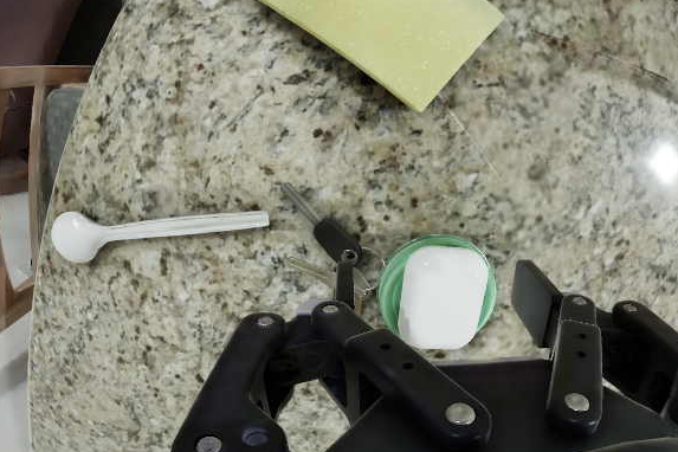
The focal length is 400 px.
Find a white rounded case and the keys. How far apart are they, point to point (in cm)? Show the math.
White rounded case: at (428, 312), depth ≈ 20.7 cm
Keys: at (327, 227), depth ≈ 21.8 cm
Offset in the image plane ≈ 7.1 cm
Depth offset = 21.8 − 20.7 = 1.1 cm
Straight-line distance = √(offset in the image plane² + depth offset²) = √(7.1² + 1.1²) = 7.2 cm
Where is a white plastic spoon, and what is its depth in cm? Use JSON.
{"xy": [83, 239], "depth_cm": 21.2}
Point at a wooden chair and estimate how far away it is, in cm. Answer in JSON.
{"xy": [50, 107], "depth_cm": 47.1}
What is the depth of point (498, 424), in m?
0.078
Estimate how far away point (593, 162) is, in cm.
21.1
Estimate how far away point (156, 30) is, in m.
0.172
